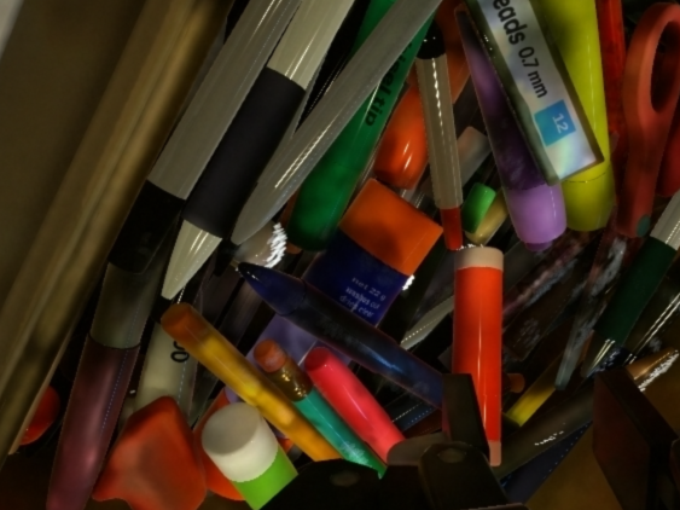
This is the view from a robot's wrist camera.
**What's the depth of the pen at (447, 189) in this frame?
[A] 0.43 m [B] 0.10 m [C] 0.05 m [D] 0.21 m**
D

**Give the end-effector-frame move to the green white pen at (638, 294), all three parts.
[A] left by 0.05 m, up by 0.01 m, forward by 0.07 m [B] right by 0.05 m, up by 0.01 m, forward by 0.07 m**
B

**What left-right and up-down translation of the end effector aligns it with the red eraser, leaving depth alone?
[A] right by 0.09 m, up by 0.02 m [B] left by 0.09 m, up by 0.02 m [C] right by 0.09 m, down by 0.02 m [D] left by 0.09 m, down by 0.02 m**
D

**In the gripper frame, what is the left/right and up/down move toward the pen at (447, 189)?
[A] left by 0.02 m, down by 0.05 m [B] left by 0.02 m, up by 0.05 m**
B

